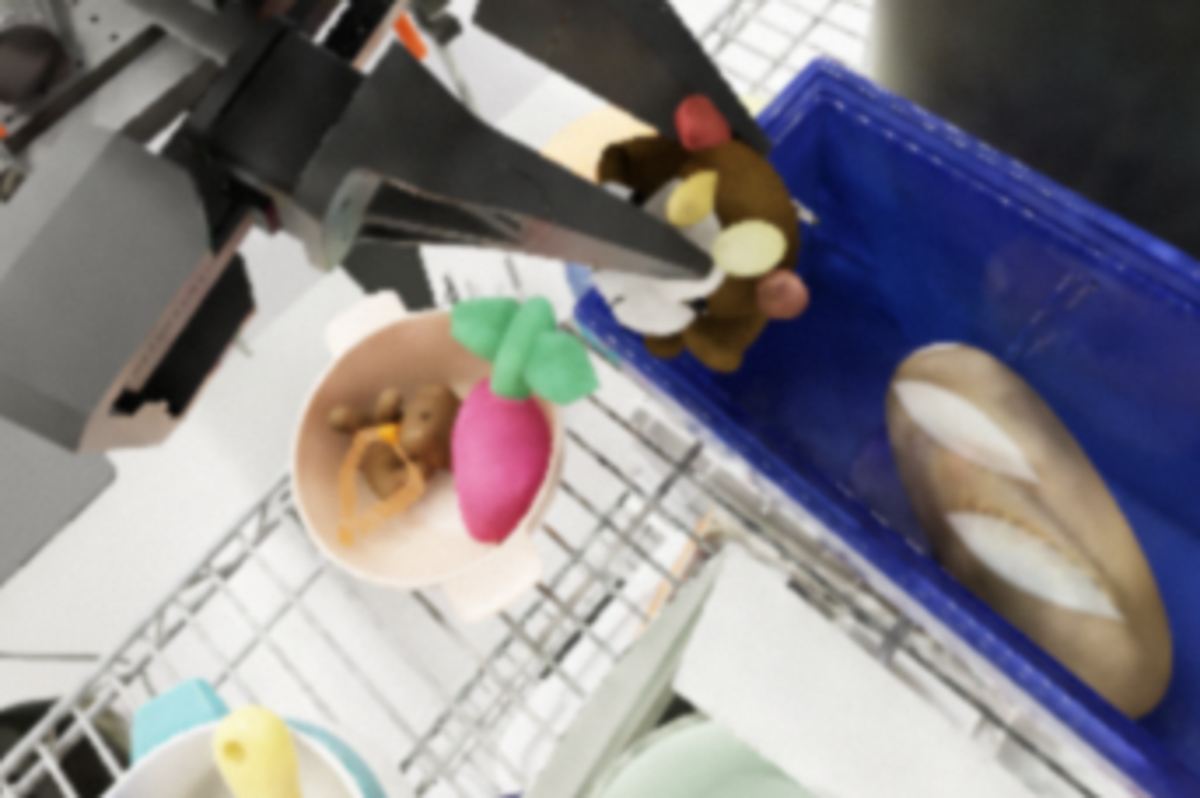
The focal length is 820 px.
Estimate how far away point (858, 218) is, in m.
0.338
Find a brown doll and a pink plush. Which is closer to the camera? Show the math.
Brown doll: pixel (708, 204), depth ≈ 15.9 cm
Pink plush: pixel (495, 411), depth ≈ 34.2 cm
Depths: 15.9 < 34.2
Closer: brown doll
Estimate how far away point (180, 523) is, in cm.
119.2
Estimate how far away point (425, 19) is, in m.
0.562
